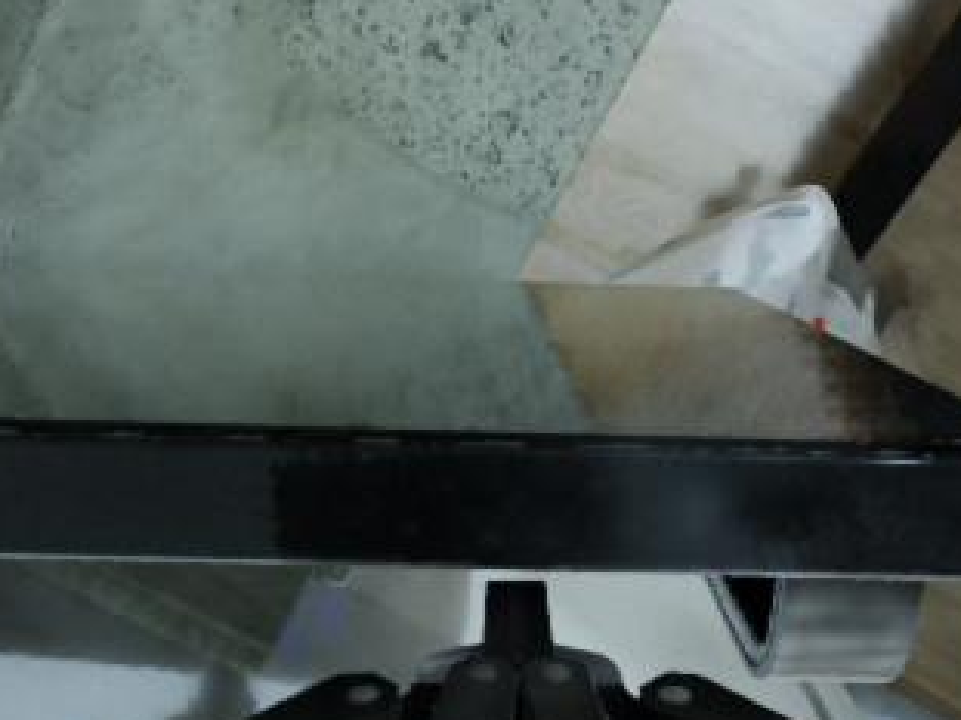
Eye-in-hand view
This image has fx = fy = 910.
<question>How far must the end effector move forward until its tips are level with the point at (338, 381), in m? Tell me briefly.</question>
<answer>Something like 0.021 m.</answer>
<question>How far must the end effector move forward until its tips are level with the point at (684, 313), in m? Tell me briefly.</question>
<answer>Something like 0.145 m.</answer>
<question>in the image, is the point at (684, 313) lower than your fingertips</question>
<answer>No.</answer>
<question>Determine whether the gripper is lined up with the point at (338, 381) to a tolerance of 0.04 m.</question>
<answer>No.</answer>
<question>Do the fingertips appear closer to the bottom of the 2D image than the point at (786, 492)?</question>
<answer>Yes.</answer>
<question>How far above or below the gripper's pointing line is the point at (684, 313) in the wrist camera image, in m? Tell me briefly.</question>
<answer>Move 0.046 m up.</answer>
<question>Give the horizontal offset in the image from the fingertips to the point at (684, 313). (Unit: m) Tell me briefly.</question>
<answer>I'd say 0.061 m right.</answer>
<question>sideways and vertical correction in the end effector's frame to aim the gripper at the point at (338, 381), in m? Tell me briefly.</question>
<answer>It's 0.039 m left and 0.047 m up.</answer>
